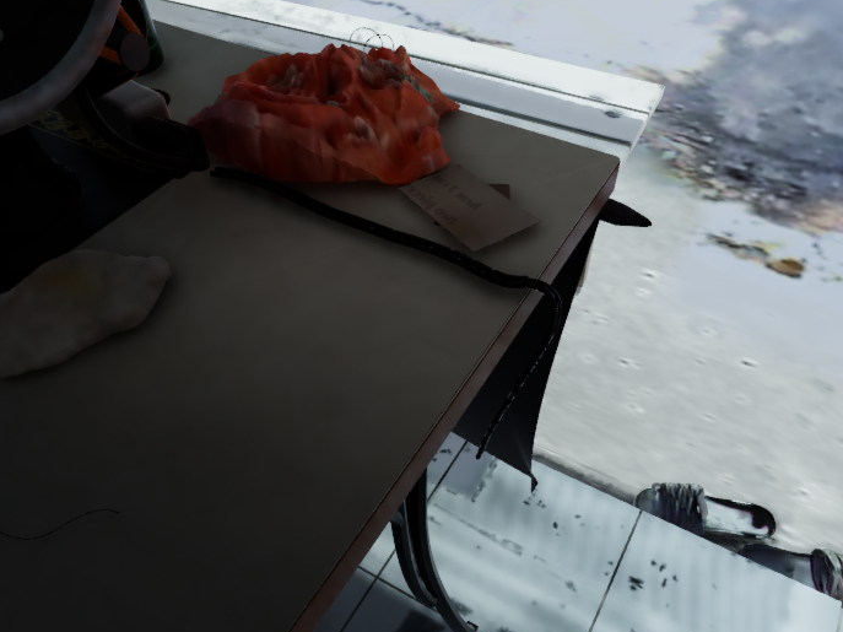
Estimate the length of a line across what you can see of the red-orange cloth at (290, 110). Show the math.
Actual span ≈ 12.0 cm
Edge pixels: (205, 106), (439, 118)
Apparent span = √((439 - 205)² + (118 - 106)²) = 234 px
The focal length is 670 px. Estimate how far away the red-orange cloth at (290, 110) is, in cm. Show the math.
Depth = focal length · actual span / apparent span = 670 · 12.0 / 234 = 34.4 cm
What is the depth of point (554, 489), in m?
1.069
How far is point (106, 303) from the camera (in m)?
0.264
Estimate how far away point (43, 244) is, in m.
0.300
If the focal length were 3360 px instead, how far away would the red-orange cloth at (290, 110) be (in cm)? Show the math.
Depth = focal length · actual span / apparent span = 3360 · 12.0 / 234 = 172.3 cm
